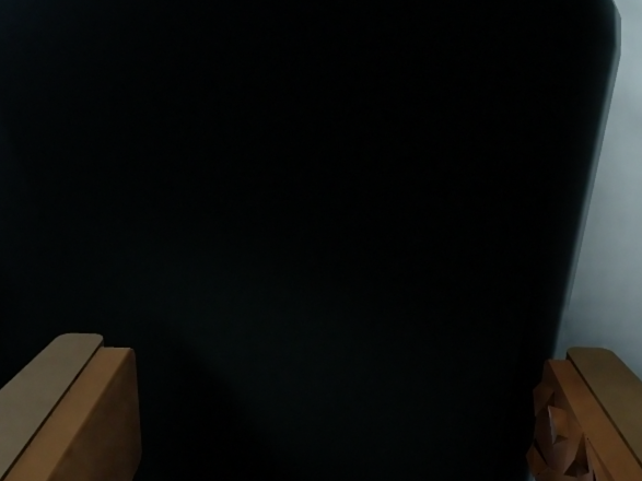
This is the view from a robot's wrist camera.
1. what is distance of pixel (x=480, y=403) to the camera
About 62mm.
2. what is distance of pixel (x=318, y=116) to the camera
About 68mm.
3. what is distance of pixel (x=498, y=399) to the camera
About 63mm.
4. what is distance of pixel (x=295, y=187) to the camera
About 69mm.
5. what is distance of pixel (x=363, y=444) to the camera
About 64mm.
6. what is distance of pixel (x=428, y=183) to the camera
About 61mm.
